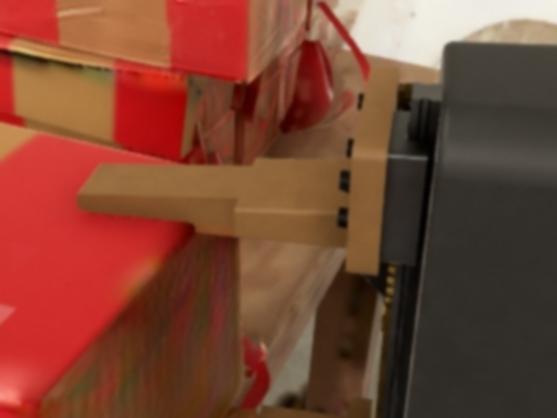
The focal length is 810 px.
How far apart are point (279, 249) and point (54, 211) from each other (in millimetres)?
411

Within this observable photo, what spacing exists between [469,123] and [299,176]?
0.04 m

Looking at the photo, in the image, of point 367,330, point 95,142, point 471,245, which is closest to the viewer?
point 471,245

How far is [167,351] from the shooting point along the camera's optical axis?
0.561 ft

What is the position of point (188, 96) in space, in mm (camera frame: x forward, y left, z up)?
(515, 58, 72)

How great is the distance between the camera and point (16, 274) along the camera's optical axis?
15.6 centimetres

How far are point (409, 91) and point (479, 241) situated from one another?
4.1 centimetres

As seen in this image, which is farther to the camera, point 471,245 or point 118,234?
point 118,234

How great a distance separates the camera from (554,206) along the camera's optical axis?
0.439ft

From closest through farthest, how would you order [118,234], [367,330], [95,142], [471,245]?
[471,245], [118,234], [95,142], [367,330]

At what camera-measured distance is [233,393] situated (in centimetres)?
21.4

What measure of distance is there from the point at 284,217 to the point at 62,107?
43.4 centimetres

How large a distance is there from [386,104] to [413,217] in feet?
0.08

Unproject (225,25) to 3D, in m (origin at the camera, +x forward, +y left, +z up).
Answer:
(0.470, 0.031, 0.106)

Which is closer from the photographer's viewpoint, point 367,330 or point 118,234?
point 118,234

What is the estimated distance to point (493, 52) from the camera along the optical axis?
6.08 inches

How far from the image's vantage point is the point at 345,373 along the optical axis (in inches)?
41.65

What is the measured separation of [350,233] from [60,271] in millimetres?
57

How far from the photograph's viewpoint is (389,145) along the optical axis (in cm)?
14.1

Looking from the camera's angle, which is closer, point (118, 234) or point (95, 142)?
point (118, 234)

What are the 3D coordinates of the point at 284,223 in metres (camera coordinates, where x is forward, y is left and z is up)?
(0.161, -0.001, -0.003)

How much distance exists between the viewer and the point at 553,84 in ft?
0.47

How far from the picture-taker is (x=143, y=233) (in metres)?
0.17
